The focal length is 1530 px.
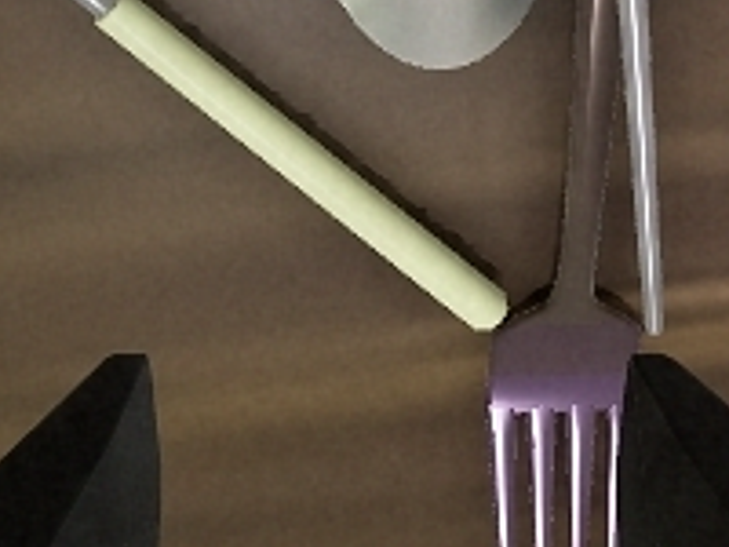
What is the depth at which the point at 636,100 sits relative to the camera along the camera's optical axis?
0.20 metres

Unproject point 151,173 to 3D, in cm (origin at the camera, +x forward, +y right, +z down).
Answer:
(22.4, -3.2, -1.5)

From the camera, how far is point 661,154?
0.737 ft

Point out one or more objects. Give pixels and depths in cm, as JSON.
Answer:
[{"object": "cream-handled chopstick", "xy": [154, 38], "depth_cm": 20.1}, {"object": "purple fork", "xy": [541, 381], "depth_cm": 25.2}]

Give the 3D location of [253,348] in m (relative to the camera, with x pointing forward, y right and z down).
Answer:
(0.250, -0.018, 0.012)

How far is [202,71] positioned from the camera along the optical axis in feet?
0.67

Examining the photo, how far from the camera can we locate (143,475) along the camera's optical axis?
0.11 meters

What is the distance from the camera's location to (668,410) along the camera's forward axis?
0.331 feet

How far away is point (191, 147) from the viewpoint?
22.1 cm

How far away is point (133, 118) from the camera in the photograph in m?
0.22

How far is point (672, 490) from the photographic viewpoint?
0.323 feet
